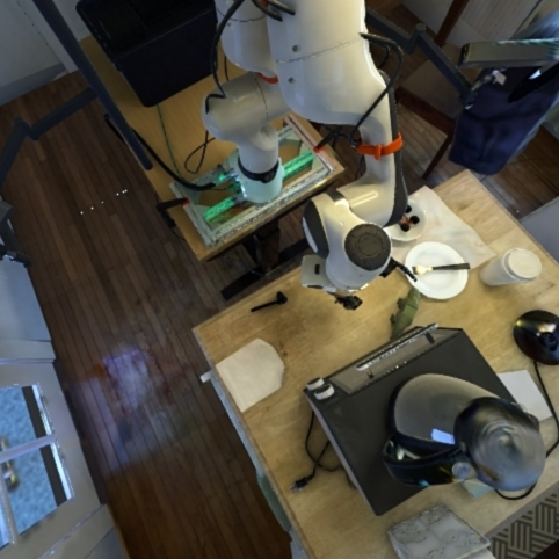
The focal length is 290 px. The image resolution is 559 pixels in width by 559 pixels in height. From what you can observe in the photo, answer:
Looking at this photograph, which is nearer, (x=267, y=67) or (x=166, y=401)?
(x=267, y=67)

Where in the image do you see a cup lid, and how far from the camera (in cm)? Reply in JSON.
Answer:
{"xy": [520, 260], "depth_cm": 81.0}

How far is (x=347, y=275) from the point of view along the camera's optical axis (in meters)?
0.479

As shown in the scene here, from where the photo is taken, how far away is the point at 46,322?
5.545ft

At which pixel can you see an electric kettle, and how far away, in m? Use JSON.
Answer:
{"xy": [481, 429], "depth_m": 0.430}

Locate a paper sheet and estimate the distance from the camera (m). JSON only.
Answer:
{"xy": [252, 362], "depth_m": 0.824}

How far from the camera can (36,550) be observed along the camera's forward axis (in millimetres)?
1054

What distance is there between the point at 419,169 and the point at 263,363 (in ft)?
6.124

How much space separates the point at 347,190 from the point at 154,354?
1579 millimetres

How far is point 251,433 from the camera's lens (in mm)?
782

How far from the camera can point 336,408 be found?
0.616 m

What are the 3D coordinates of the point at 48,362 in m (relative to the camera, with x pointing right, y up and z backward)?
(-1.381, -0.493, -1.598)

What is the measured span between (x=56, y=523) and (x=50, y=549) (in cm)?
8.3

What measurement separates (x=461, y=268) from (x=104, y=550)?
1.930 meters

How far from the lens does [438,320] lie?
0.884 m

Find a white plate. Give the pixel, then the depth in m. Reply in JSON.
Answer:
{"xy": [433, 278], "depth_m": 0.909}

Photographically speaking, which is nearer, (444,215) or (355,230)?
(355,230)

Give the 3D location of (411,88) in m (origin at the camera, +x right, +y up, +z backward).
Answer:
(0.714, 1.060, -1.672)

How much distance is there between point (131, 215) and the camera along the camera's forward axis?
1899 millimetres

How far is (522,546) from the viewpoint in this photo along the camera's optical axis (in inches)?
61.06

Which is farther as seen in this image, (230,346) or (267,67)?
(230,346)
